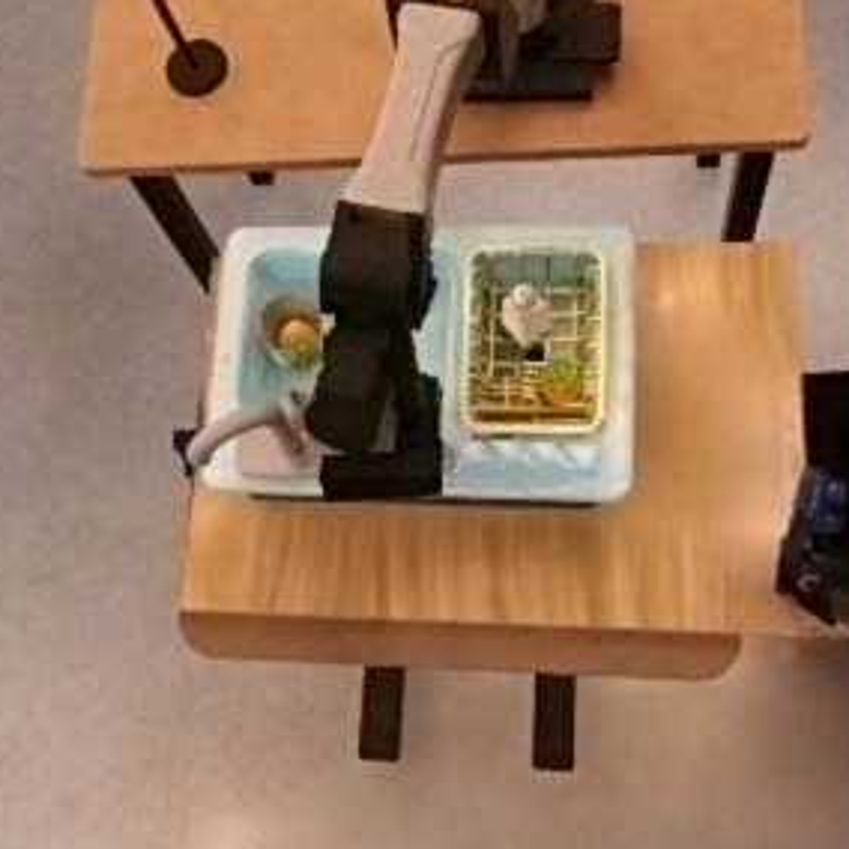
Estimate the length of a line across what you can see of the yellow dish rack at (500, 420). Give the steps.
Real size ~ 13.2 cm
Edge pixels: (463, 340), (606, 340)
Size in the image = 606 - 463 = 143 px
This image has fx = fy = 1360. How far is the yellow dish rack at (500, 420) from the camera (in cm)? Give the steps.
Distance = focal length * real size / size in the image = 1360 * 13.2 / 143 = 125.5 cm
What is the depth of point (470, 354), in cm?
126.9
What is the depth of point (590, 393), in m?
1.237
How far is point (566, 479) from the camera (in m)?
1.224
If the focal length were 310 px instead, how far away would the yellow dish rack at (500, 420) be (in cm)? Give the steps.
Distance = focal length * real size / size in the image = 310 * 13.2 / 143 = 28.6 cm
